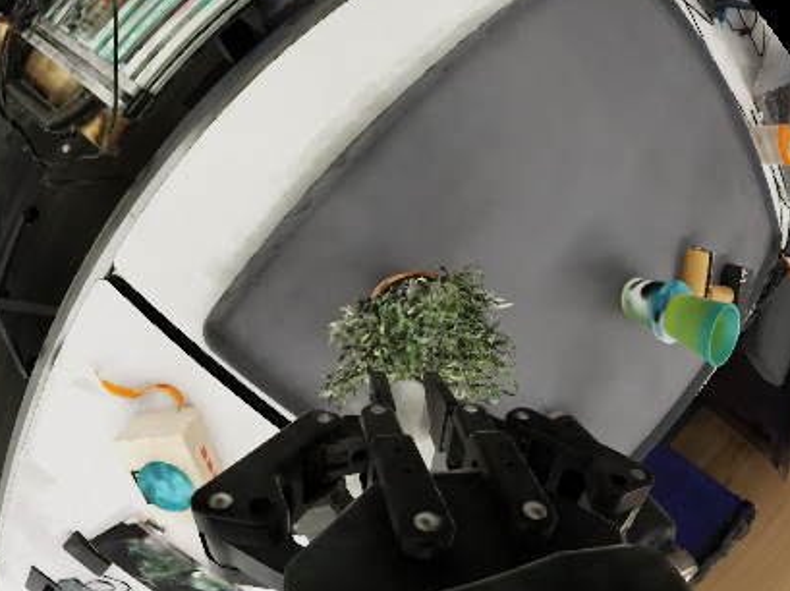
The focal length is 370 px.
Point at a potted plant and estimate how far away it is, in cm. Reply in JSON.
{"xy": [408, 346], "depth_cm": 24.7}
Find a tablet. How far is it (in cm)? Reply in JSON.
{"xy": [140, 555], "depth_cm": 49.3}
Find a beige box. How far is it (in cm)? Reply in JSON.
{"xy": [169, 441], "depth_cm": 35.0}
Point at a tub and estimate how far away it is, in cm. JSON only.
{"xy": [696, 329], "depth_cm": 24.2}
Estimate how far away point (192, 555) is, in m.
0.50
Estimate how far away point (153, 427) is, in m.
0.37
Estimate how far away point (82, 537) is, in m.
0.49
